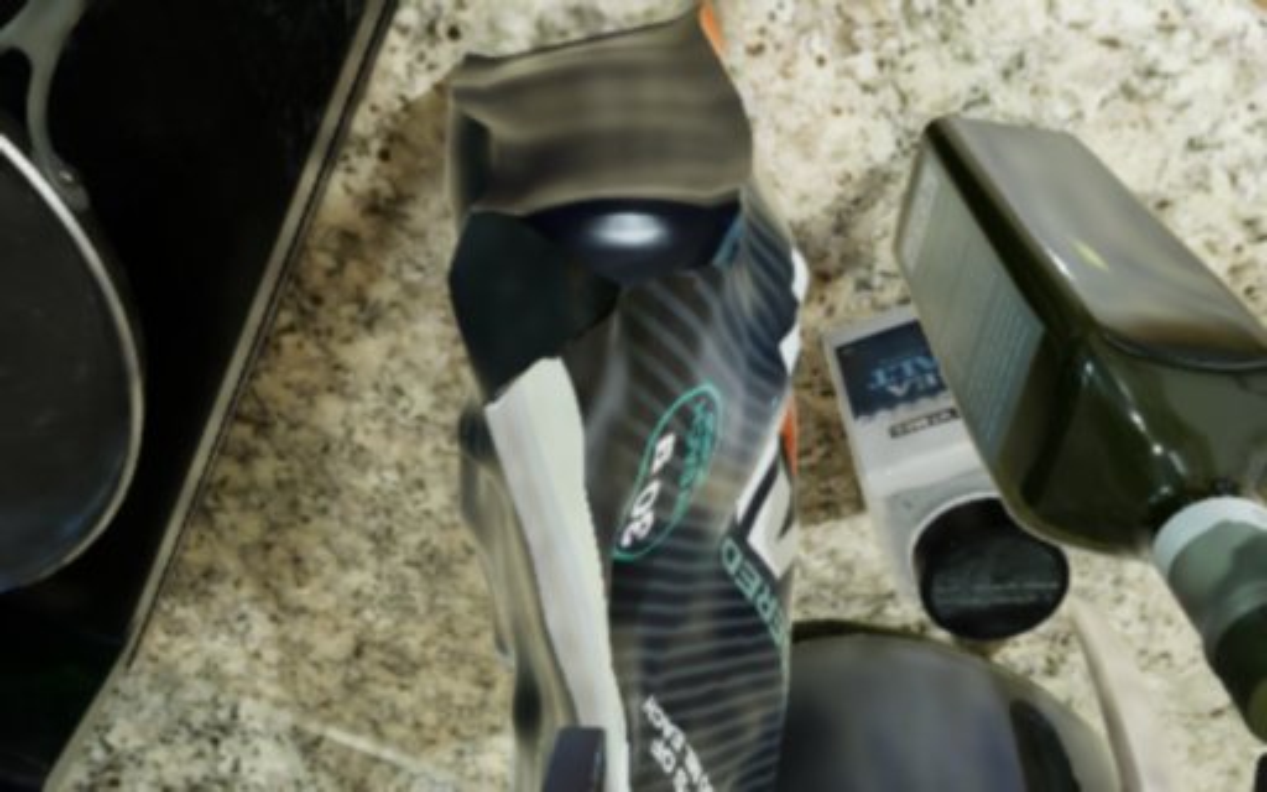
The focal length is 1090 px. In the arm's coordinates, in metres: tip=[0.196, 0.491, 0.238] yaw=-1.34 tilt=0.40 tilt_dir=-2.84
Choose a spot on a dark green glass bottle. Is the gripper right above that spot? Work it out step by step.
Dark green glass bottle: pixel (1085, 424)
Going straight down, the gripper lands at: (783, 241)
Gap right in the image: about 0.080 m
Gap up in the image: about -0.033 m
Image right, in the arm's axes = (cos(yaw), sin(yaw)) = (cos(-1.34), sin(-1.34)) = (0.229, -0.973)
Image up, in the arm's axes = (-sin(yaw), cos(yaw)) = (0.973, 0.229)
Move = gap right * image right + gap up * image up = 0.080 * (0.229, -0.973) + (-0.033) * (0.973, 0.229) = (-0.014, -0.085) m
New position = tip + move = (0.196, 0.491) + (-0.014, -0.085) = (0.182, 0.406) m
Distance to move = sqrt((-0.014)^2 + (-0.085)^2) = 0.086 m
Lined up (within 0.02 m)? 0.086 >= 0.02, so no
